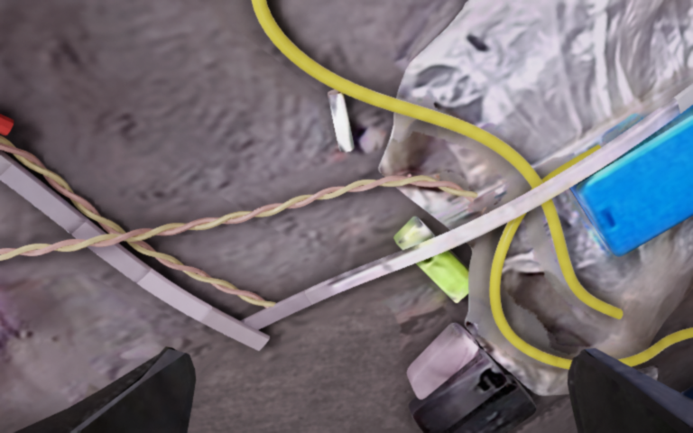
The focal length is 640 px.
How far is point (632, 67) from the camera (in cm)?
38.3
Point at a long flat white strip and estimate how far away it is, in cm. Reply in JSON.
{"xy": [556, 185], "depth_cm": 38.4}
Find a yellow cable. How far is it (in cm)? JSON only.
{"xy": [498, 262], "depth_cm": 40.8}
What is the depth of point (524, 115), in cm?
38.3
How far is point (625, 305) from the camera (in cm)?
45.2
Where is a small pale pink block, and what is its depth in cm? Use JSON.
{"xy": [444, 362], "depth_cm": 45.4}
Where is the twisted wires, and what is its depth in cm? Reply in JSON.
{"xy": [460, 191], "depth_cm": 38.9}
